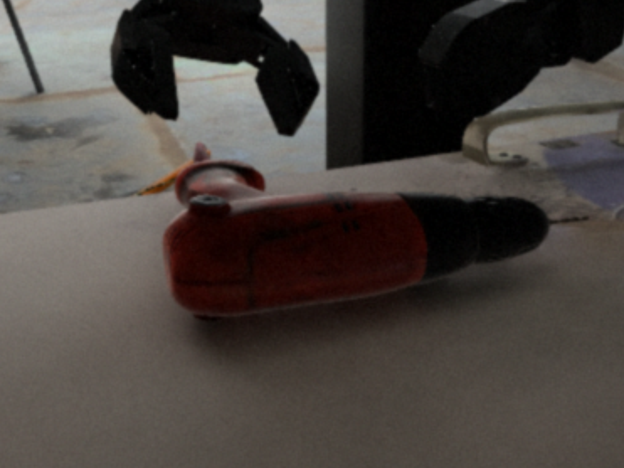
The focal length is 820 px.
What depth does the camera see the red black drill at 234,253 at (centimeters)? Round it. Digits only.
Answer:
44
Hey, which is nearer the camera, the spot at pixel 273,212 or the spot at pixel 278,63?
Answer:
spot at pixel 273,212
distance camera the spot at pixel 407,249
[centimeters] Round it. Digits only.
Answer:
48
